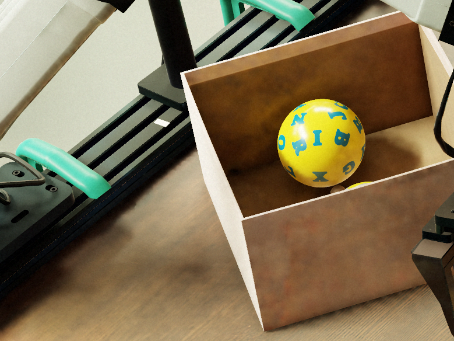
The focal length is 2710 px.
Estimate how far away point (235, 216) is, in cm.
187.6
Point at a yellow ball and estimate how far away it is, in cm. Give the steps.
Position in the image: (326, 135)
Edge pixels: (277, 143), (365, 143)
Size in the image = 365 - 277 = 88 px
True size ≈ 6.5 cm
Depth = focal length · true size / size in the image = 2710 · 6.5 / 88 = 200.2 cm
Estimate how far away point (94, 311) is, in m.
1.953
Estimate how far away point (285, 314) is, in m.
1.906
